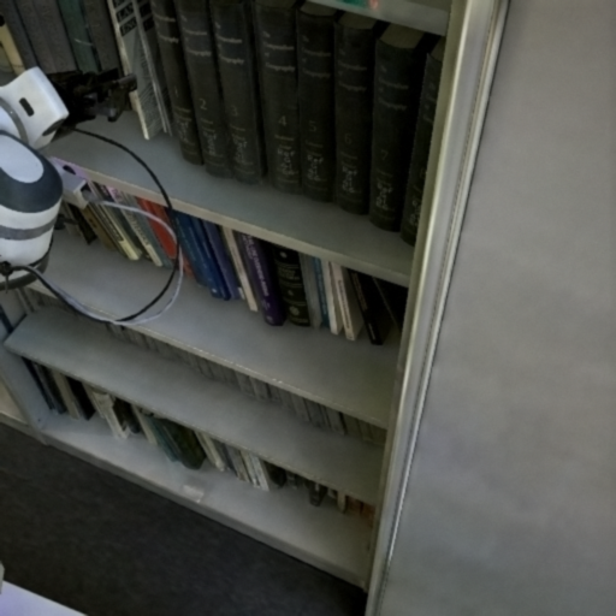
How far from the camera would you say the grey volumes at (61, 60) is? Estimated at 1184 millimetres.
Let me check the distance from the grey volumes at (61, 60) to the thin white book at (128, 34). Somewhere around 190 millimetres.
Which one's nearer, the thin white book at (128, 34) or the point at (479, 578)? Looks like the thin white book at (128, 34).
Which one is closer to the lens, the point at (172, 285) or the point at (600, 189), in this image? The point at (600, 189) is in front.
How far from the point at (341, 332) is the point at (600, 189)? Approximately 845 millimetres.
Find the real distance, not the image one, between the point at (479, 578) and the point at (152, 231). The distance is about 840 millimetres.
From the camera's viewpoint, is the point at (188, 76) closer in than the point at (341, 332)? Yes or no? Yes
